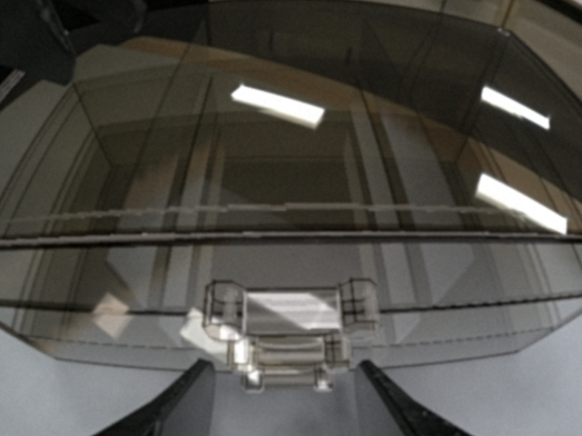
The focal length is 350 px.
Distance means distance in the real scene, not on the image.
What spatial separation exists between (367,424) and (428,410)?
0.03m

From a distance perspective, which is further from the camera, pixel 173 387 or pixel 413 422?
pixel 173 387

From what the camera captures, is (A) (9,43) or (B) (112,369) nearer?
(A) (9,43)

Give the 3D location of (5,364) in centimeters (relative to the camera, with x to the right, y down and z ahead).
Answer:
(-15.7, 7.5, 13.1)

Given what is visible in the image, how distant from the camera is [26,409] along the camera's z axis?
11.8 cm

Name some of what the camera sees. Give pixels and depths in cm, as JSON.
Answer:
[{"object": "smoky clear drawer box", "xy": [150, 205], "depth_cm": 6.1}]

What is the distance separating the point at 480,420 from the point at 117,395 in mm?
169

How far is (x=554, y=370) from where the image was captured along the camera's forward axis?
13.5cm

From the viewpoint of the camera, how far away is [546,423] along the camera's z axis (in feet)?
0.39

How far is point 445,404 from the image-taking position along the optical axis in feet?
0.42

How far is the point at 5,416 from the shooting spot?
11.3 centimetres

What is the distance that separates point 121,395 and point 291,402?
0.255 feet

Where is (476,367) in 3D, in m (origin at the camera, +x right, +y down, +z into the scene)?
(0.091, 0.070, 0.139)

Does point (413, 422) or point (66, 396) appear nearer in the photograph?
point (413, 422)

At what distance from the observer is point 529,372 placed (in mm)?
136

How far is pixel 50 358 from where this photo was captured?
0.14 m

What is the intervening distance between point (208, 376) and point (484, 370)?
5.05 inches

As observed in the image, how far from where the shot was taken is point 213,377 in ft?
0.39
